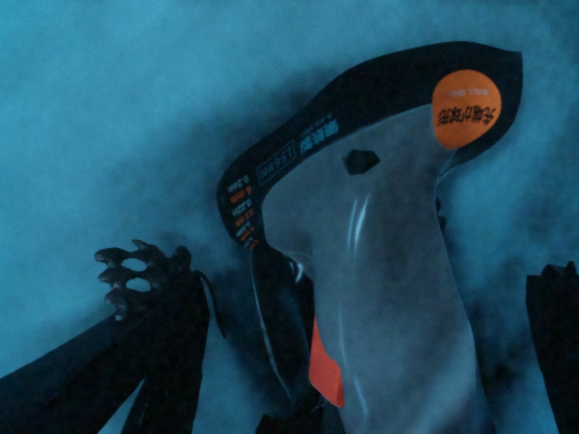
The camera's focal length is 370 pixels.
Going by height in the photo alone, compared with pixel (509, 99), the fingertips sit lower.
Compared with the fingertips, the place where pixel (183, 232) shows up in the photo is higher.
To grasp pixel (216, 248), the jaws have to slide left.
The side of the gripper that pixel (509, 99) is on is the right.
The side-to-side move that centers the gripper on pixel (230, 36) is 0.03 m left.
